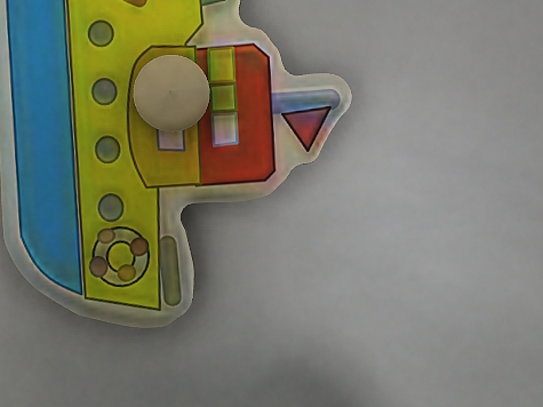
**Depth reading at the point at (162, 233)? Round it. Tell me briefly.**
About 0.15 metres.

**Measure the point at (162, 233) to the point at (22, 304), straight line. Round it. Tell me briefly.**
approx 0.03 metres

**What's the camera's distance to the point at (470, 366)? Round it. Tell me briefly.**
About 0.15 metres.

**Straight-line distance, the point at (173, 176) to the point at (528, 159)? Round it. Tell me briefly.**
~0.07 metres

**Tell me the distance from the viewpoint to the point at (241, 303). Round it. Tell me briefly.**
I'd say 0.15 metres.

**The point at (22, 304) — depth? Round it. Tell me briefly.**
Roughly 0.15 metres from the viewpoint.

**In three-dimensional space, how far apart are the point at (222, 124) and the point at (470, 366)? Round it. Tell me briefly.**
About 0.06 metres.

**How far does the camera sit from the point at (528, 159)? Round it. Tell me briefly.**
Estimated at 0.15 metres.

